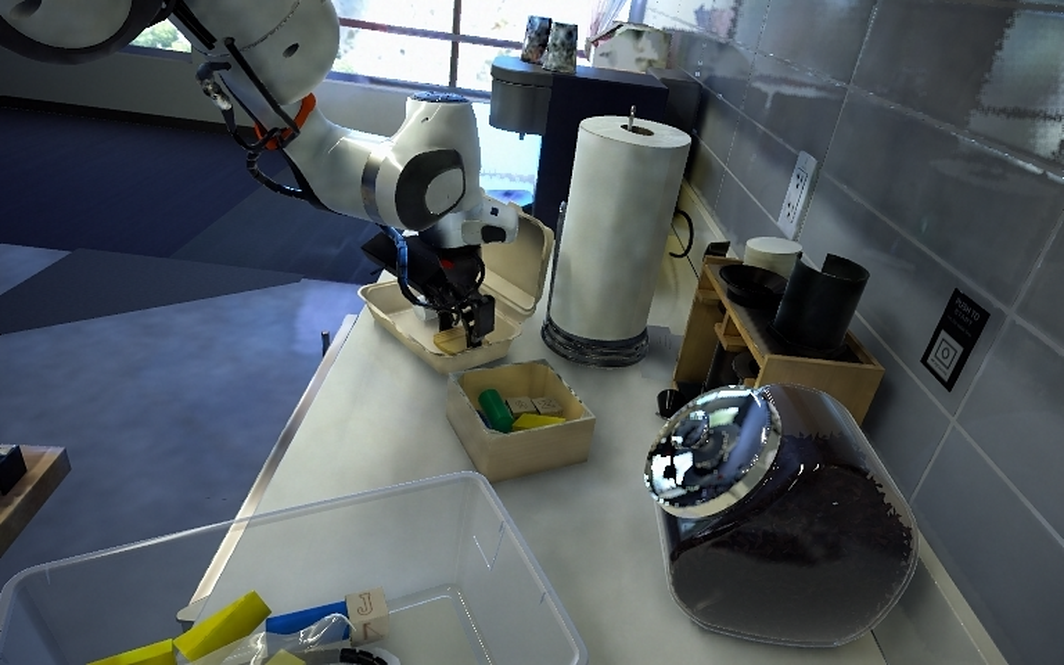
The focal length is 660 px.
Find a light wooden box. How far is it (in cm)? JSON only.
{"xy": [538, 456], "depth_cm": 72.7}
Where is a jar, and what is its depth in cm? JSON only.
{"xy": [804, 590], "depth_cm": 52.6}
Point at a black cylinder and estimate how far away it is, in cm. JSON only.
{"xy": [822, 334], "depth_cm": 63.5}
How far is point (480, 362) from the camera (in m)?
0.916
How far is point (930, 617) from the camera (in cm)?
53.2
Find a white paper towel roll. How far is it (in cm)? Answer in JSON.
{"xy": [625, 171], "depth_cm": 81.6}
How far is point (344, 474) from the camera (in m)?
0.703
